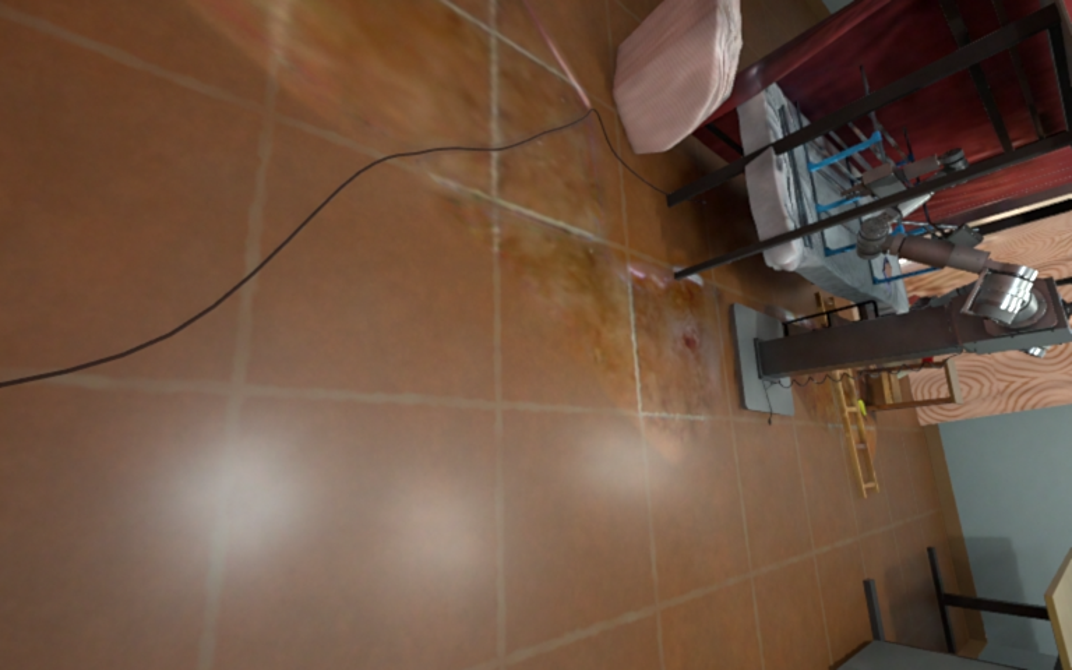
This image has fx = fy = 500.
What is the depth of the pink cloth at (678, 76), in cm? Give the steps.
Real size ≈ 47.3 cm
Edges: (614, 76), (733, 76)
Size in the image = 733 - 614 = 119 px
Distance from the camera = focal length * real size / size in the image = 500 * 47.3 / 119 = 198.7 cm
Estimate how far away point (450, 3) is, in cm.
152.3
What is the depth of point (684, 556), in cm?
170.8
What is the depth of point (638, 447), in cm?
166.8
